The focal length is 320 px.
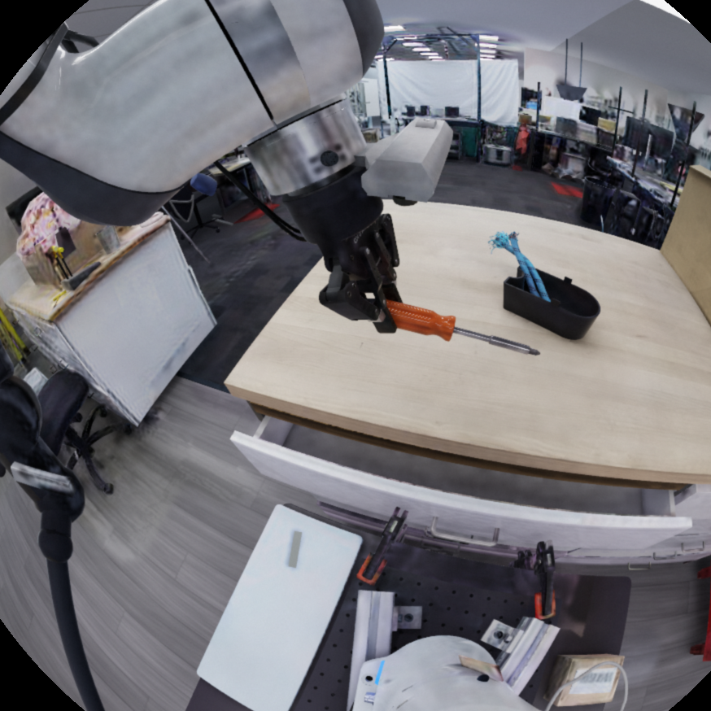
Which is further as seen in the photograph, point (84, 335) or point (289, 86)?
point (84, 335)

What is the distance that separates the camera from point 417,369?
455 millimetres

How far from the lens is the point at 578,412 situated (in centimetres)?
36.1

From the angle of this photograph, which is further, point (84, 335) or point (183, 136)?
point (84, 335)

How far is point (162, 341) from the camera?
4.988ft

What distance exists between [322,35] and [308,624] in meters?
0.55

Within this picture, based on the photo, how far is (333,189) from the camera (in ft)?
0.68

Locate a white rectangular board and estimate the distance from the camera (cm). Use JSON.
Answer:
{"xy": [273, 670], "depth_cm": 27.2}

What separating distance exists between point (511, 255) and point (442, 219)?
0.26 metres

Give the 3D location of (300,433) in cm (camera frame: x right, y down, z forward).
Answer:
(-10.6, 14.8, 58.6)

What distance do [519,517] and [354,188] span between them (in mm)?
409

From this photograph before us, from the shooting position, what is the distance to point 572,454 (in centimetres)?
32.2

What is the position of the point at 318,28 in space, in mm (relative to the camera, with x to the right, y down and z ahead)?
(-17, -121, 72)

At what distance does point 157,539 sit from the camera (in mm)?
1055

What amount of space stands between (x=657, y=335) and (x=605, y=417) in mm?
296

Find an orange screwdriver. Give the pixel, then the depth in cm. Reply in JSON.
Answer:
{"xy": [419, 322], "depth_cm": 32.3}

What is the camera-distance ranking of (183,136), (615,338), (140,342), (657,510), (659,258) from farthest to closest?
(140,342) > (659,258) > (615,338) > (657,510) > (183,136)

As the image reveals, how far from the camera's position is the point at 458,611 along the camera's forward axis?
1.014 ft

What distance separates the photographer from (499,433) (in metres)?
0.36
